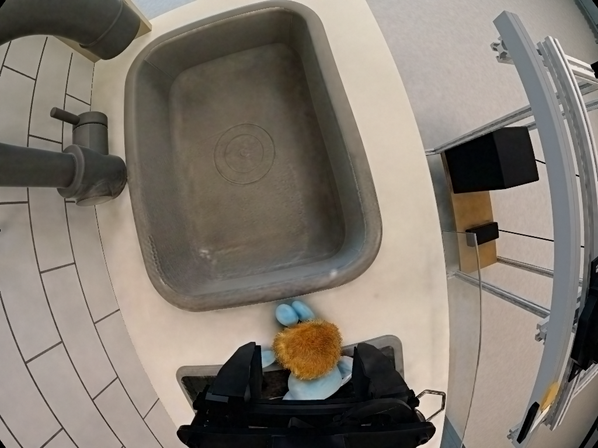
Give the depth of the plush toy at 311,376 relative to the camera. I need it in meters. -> 0.142 m.
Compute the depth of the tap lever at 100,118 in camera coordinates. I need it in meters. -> 0.140 m.
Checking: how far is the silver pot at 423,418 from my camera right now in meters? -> 0.143 m.
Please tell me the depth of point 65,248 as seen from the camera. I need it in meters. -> 0.133 m.
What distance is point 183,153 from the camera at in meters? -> 0.236 m.
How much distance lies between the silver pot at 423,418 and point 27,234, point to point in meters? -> 0.318 m.
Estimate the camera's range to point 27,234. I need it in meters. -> 0.098 m.
